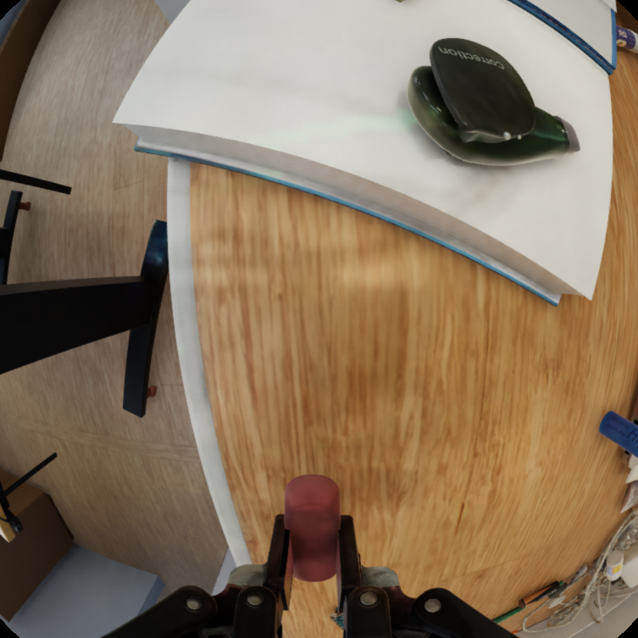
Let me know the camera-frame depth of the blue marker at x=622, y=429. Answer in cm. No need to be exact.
That's 12 cm.
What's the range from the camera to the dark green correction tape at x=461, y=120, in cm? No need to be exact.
The dark green correction tape at x=461, y=120 sits about 6 cm away.
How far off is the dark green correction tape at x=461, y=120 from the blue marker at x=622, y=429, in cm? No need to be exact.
Just about 21 cm.
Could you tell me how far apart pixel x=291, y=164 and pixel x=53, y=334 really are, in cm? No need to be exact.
About 56 cm, straight-line.
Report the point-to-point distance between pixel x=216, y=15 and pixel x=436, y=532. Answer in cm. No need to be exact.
~31 cm
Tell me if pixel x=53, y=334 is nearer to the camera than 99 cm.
Yes
